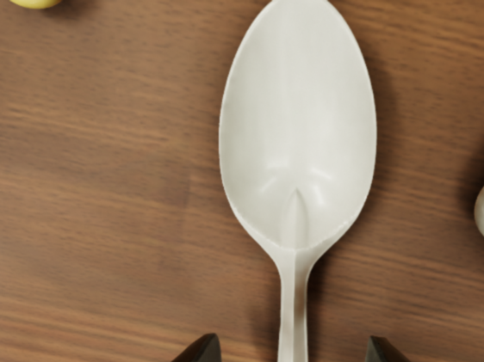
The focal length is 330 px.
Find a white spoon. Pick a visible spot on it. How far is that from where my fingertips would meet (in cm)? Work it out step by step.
Where the fingertips would meet: pixel (293, 353), depth: about 9.2 cm
White spoon: pixel (291, 133), depth: about 8.3 cm
Ahead = object depth - fingertip depth = 8.3 - 9.2 = -0.9 cm
Right of the fingertips: about -0.1 cm
Down from the fingertips: about -6.0 cm
Distance = sqrt(ahead^2 + right^2 + down^2) = sqrt((-0.9)^2 + (-0.1)^2 + (-6.0)^2) = 6.1 cm
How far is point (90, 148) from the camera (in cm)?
9.1
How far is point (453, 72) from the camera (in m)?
0.079
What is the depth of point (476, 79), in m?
0.080
